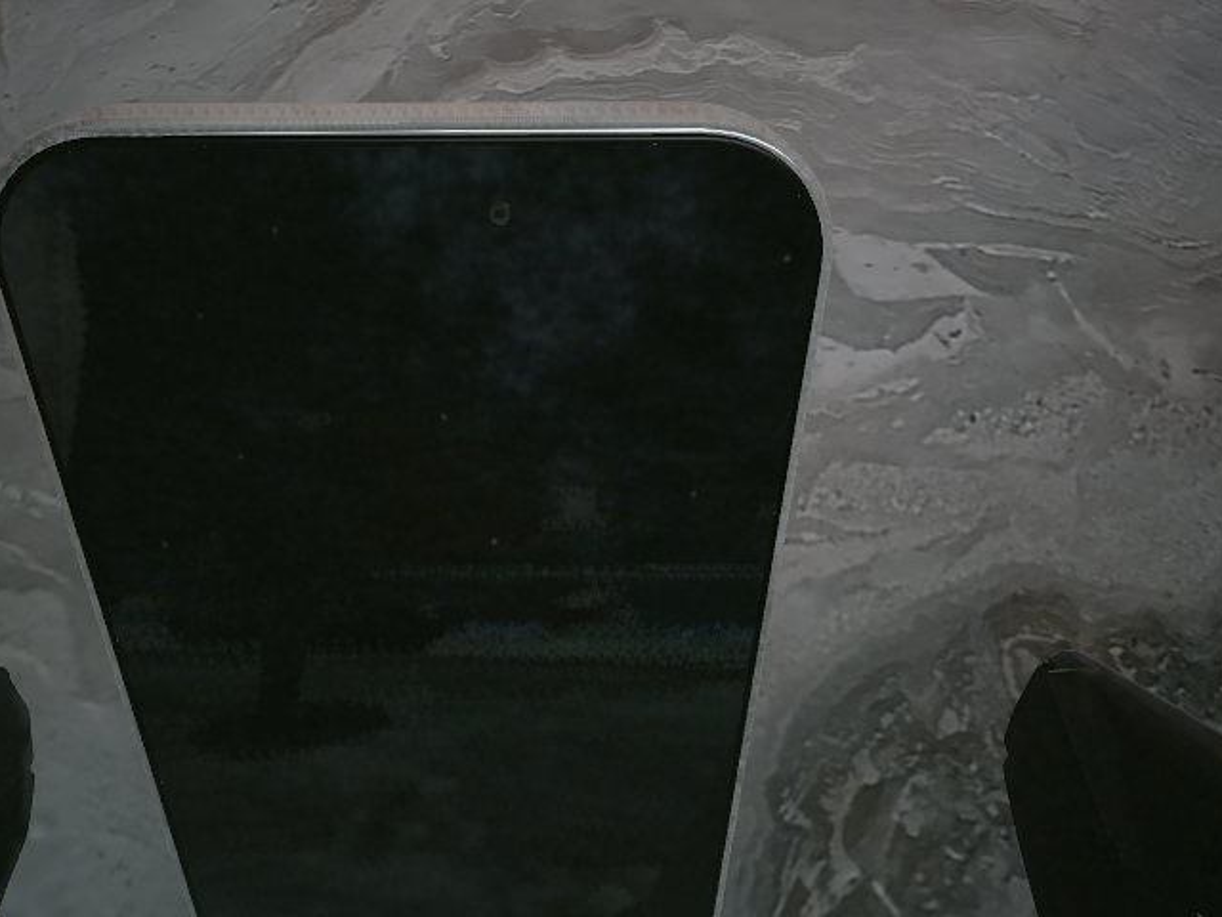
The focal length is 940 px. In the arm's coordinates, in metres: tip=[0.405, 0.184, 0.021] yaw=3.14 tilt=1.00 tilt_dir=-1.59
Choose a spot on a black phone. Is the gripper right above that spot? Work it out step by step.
Black phone: pixel (373, 564)
Where the gripper would land: (520, 754)
Gap right in the picture ≈ -0.015 m
Gap up in the picture ≈ 0.016 m
Picture right, in the arm's axes = (cos(yaw), sin(yaw)) = (cos(3.14), sin(3.14)) = (-1.000, 0.002)
Picture up, in the arm's axes = (-sin(yaw), cos(yaw)) = (-0.002, -1.000)
Move = gap right × picture right + gap up × picture up = -0.015 × (-1.000, 0.002) + 0.016 × (-0.002, -1.000) = (0.015, -0.016) m
Target = tip + move = (0.405, 0.184) + (0.015, -0.016) = (0.420, 0.168) m
Distance to move = √(0.015² + (-0.016)²) = 0.022 m
Lined up (within 0.02 m)? 0.022 ≥ 0.02, so no
